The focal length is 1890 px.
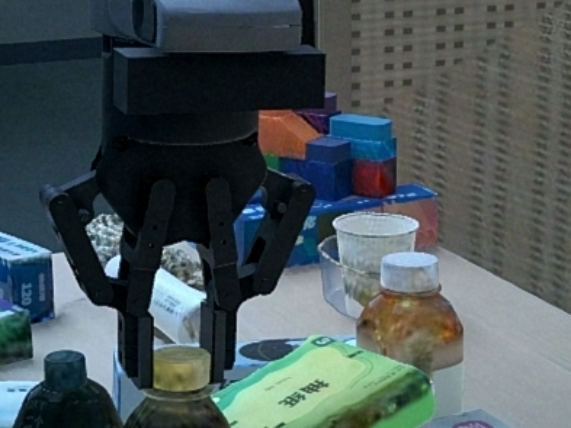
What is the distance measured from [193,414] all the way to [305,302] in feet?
2.512

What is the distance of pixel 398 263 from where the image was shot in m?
1.289

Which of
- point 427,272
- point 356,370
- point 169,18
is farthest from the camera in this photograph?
point 427,272

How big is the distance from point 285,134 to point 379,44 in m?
0.266

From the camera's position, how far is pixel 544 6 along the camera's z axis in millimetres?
2107

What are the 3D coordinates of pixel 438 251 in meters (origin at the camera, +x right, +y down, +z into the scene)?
(0.148, 0.037, 1.834)

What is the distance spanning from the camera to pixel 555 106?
7.032ft

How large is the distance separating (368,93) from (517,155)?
20.5 centimetres

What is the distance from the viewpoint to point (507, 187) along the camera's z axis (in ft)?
7.040

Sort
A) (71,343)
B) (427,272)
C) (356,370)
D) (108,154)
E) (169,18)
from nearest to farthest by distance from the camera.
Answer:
(169,18) → (108,154) → (356,370) → (427,272) → (71,343)

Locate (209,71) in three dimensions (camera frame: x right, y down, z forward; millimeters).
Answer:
(-33, -62, 821)

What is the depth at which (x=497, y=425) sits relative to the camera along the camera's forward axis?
1.274m

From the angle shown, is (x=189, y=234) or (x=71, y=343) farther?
(x=71, y=343)

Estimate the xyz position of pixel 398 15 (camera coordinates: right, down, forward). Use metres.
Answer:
(0.123, -0.216, 2.046)

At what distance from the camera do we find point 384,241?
1.597 meters

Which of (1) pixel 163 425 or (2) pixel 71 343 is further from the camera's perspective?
(2) pixel 71 343

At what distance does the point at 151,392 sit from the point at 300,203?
0.116 m

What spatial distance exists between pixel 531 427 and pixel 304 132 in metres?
0.530

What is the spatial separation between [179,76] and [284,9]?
5.4 centimetres

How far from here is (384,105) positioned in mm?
2065

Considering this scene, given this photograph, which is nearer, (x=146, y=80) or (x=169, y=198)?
(x=146, y=80)

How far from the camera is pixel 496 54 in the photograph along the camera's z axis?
6.889ft

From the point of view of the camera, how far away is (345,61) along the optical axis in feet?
6.665
